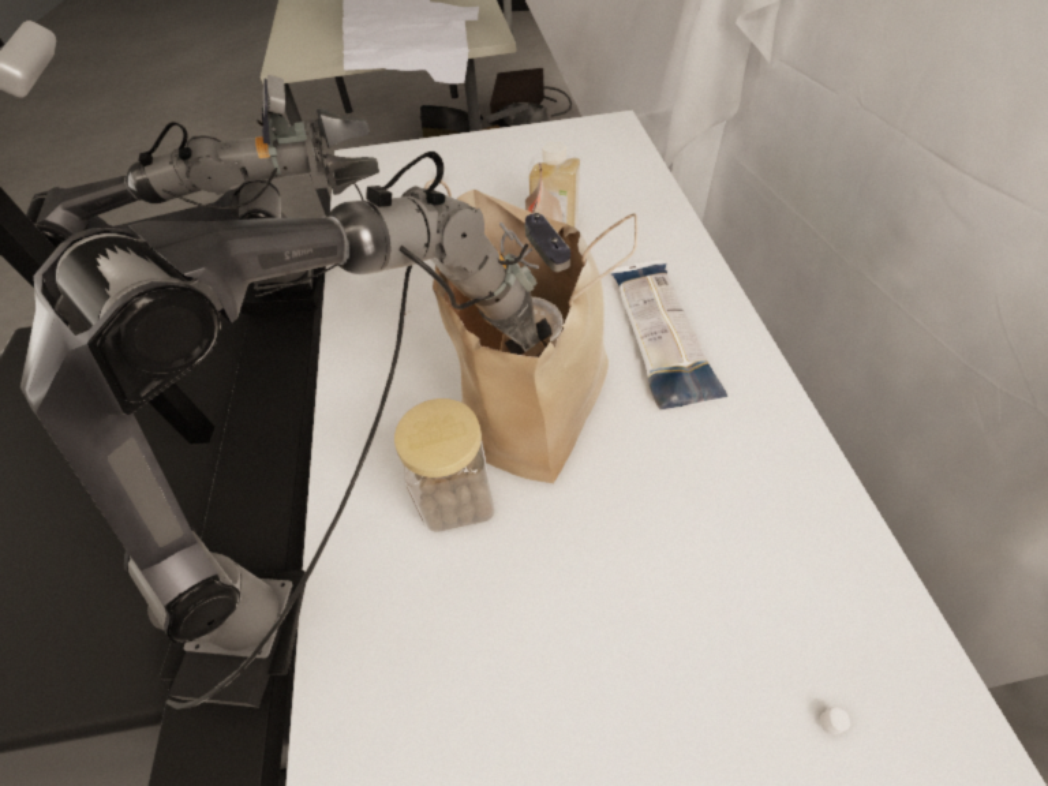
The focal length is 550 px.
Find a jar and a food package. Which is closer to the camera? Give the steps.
Jar: at (452, 463), depth: about 56.3 cm
Food package: at (655, 317), depth: about 85.1 cm
Compare the depths: 56.3 < 85.1
Closer: jar
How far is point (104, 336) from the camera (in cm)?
30.2
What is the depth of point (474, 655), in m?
0.596
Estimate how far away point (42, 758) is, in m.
0.679
